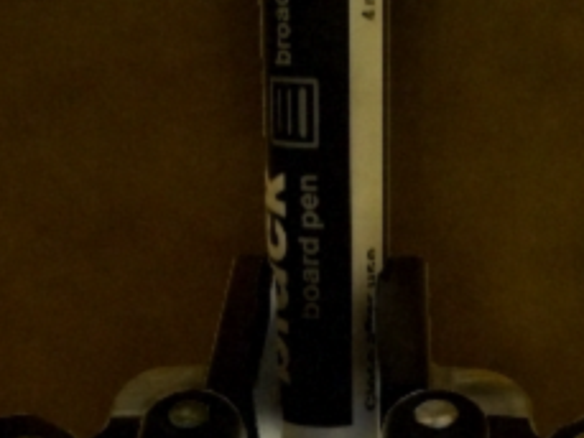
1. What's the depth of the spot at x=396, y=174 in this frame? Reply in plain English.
Seen from the camera, the spot at x=396, y=174 lies at a depth of 22.0 cm.
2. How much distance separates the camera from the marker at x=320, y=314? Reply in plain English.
The camera is separated from the marker at x=320, y=314 by 19.1 cm.
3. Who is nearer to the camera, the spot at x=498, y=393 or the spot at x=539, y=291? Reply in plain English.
In this photo, of the spot at x=498, y=393 and the spot at x=539, y=291, the one closer to the camera is the spot at x=498, y=393.
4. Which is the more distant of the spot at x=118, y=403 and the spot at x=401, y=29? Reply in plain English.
Of the spot at x=118, y=403 and the spot at x=401, y=29, the one farther from the camera is the spot at x=401, y=29.
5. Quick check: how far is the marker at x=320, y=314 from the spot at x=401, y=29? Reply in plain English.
The vector from the marker at x=320, y=314 to the spot at x=401, y=29 has a length of 4.8 cm.
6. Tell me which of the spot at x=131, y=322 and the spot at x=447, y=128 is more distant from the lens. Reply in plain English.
Between the spot at x=131, y=322 and the spot at x=447, y=128, the greater distance from the camera belongs to the spot at x=131, y=322.
